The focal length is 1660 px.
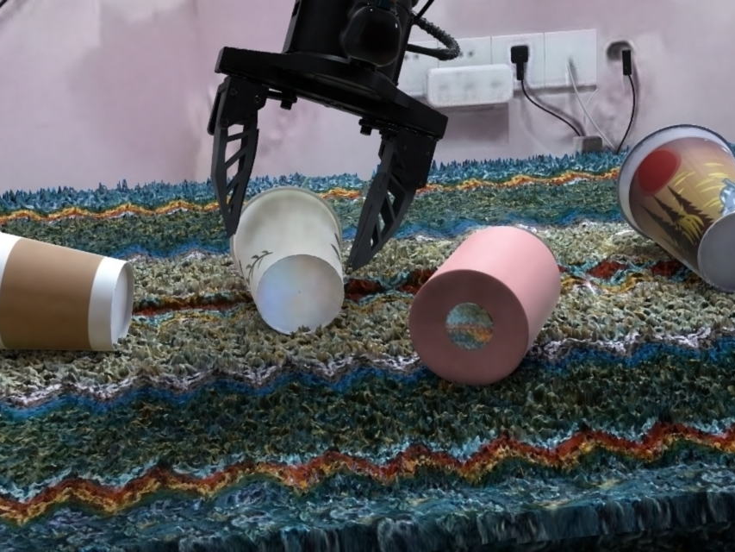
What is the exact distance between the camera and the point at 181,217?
50.44 inches

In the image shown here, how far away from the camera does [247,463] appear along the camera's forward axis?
0.805 metres

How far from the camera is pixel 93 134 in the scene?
2599 mm

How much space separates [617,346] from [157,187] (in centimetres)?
53.9

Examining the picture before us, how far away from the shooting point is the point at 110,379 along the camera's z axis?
935mm

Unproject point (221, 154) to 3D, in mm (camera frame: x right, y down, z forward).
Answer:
(-89, -74, 1007)

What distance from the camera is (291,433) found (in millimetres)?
839

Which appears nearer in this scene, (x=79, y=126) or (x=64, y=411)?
(x=64, y=411)

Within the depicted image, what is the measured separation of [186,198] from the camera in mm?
1352

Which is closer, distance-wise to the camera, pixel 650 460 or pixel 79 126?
pixel 650 460

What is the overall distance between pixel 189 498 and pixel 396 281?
1.116 ft

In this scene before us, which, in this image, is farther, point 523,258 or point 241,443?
point 523,258

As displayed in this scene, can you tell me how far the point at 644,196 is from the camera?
109.3 centimetres

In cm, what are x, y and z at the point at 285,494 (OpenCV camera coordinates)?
(-3.8, 10.1, 76.9)

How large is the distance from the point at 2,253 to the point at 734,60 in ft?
6.424

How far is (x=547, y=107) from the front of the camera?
2.689 meters

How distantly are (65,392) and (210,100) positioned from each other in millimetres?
1726
